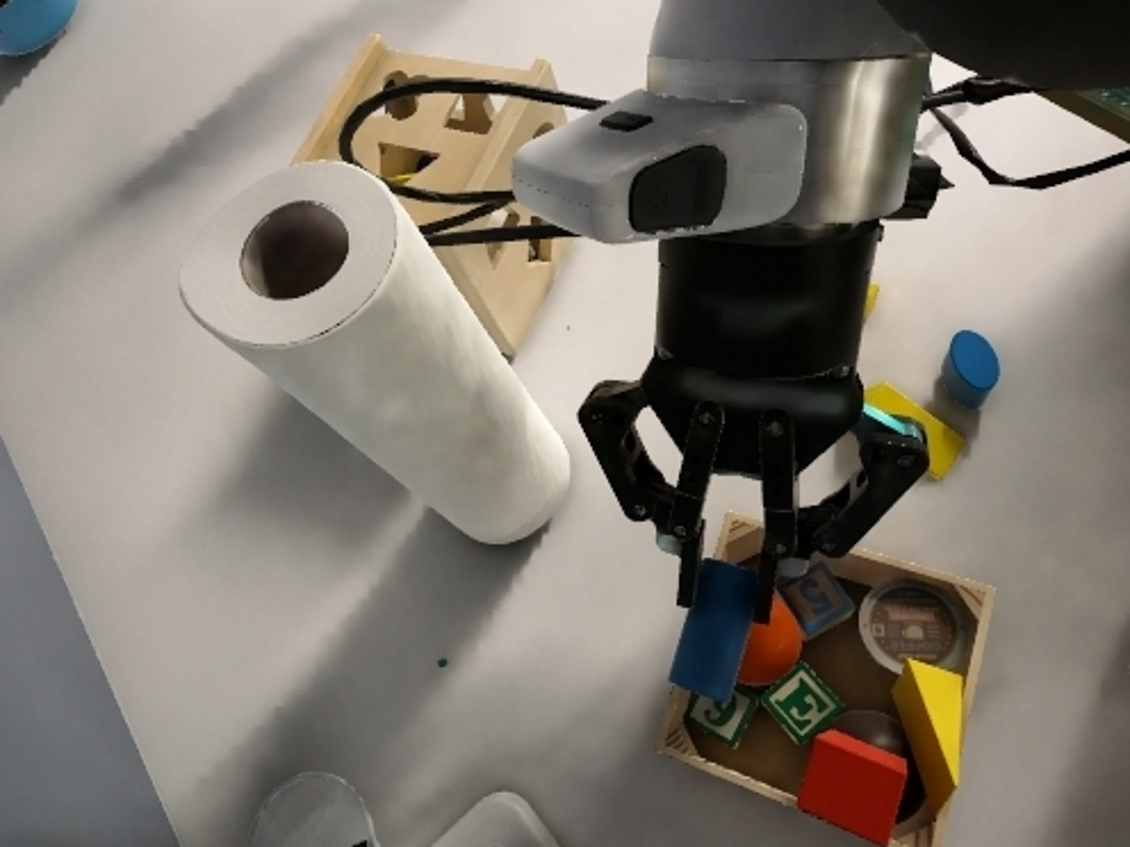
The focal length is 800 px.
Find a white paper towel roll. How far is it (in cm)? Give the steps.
Position in the image: (413, 383)
Edge pixels: (332, 427), (450, 277)
Size in the image = sqrt((450 - 332)^2 + (427 - 277)^2) = 191 px
Physical size: about 8.4 cm
Distance = focal length * physical size / size in the image = 800 * 8.4 / 191 = 35.2 cm
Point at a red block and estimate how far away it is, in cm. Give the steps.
Position in the image: (834, 773)
Edge pixels: (837, 826), (870, 744)
Size in the image = sqrt((870 - 837)^2 + (826 - 744)^2) = 88 px
Physical size: about 3.9 cm
Distance = focal length * physical size / size in the image = 800 * 3.9 / 88 = 35.5 cm
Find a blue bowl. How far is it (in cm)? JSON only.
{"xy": [23, 37], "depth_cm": 88.2}
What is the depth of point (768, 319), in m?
0.27
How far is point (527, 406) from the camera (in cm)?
44.6
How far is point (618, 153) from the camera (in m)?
0.23
